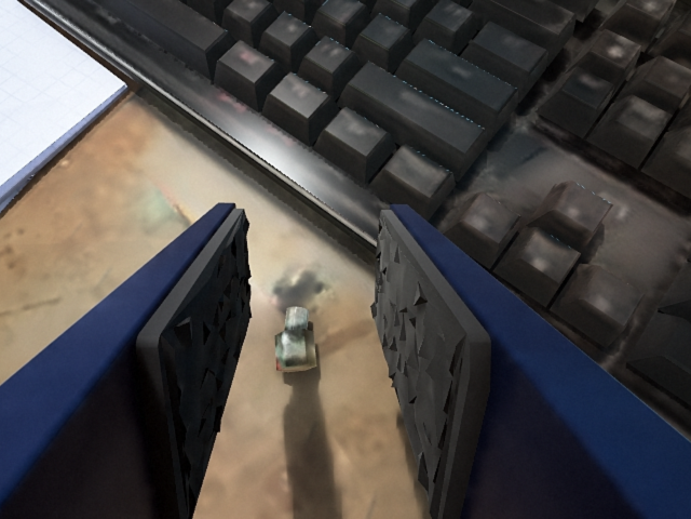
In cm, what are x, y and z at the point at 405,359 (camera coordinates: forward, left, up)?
(6.1, -0.9, -1.5)

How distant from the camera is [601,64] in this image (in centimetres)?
14.3

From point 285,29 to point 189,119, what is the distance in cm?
5.0

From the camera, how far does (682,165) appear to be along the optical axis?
0.132 m

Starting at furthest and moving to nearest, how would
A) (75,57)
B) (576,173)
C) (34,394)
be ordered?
1. (75,57)
2. (576,173)
3. (34,394)

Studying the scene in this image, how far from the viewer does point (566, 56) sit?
16.0cm

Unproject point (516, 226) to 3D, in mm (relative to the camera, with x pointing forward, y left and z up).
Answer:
(128, -52, 10)

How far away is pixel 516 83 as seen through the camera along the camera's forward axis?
0.144m

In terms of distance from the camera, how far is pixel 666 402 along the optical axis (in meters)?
0.120

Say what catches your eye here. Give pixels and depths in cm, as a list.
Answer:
- small metal bolt (295, 354): 11.8 cm

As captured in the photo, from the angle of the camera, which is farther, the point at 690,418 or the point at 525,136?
the point at 525,136

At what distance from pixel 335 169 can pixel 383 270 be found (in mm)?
75

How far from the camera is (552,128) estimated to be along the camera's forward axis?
0.491 feet

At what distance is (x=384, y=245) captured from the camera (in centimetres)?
7.8

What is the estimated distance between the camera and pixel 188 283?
46 millimetres

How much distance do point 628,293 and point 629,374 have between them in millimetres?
25

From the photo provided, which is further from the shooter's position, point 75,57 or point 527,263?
point 75,57

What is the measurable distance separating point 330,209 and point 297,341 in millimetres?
46
